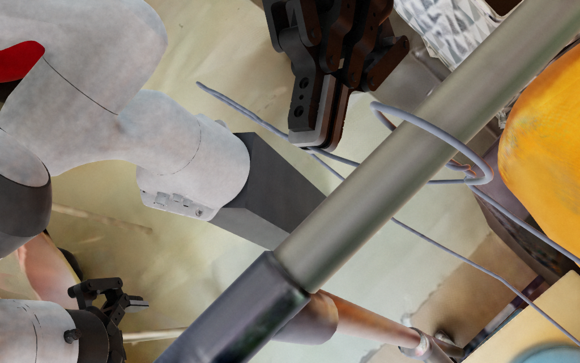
In terms of depth, which comes first from the camera: point 435,13 or the bent wire seen at 469,178? Answer: bent wire seen at 469,178
Which is nearer to us in this shot, point 305,278 or point 311,3? Answer: point 305,278
Work out whether the clothes rack seen at 237,334 or point 355,92 is the more distant one. Answer: point 355,92
